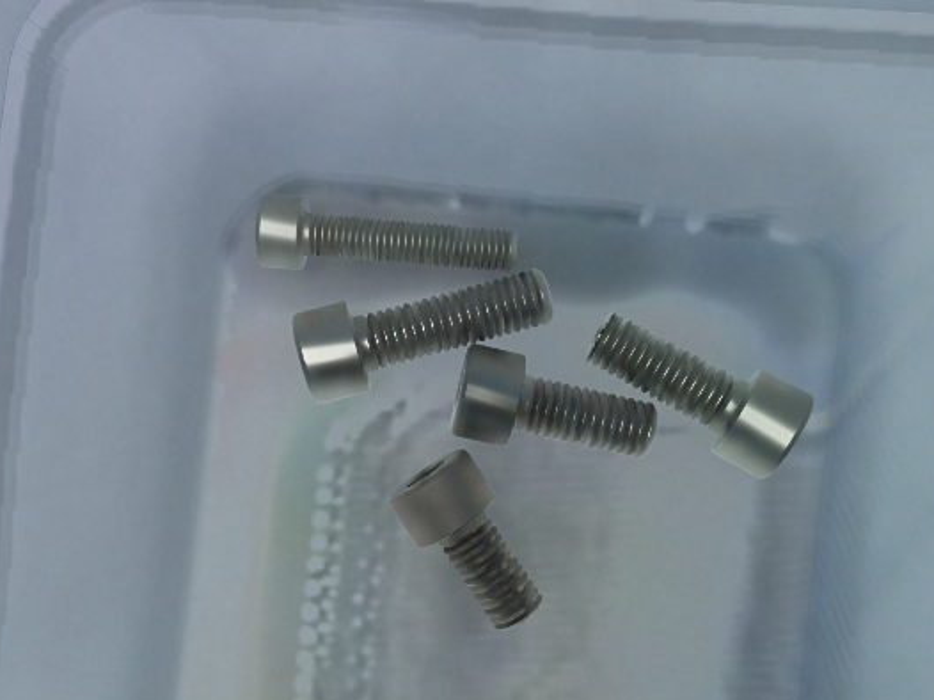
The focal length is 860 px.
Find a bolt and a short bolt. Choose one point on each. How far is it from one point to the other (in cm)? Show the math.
Bolt: at (428, 329), depth ≈ 11.6 cm
Short bolt: at (526, 407), depth ≈ 11.4 cm
Gap in the image plane ≈ 1.7 cm
Depth gap = 11.6 − 11.4 = 0.2 cm
Distance = √(gap in the image plane² + depth gap²) = √(1.7² + 0.2²) = 1.7 cm
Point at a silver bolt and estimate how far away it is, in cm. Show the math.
Position in the image: (741, 430)
Edges: (596, 331), (795, 442)
Size in pixels = √((795 − 596)² + (442 − 331)²) = 228 px
True size ≈ 2.9 cm
Distance = focal length × true size / size in pixels = 860 × 2.9 / 228 = 10.9 cm
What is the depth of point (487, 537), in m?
0.12
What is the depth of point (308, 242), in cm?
11.9
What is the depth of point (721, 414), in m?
0.11
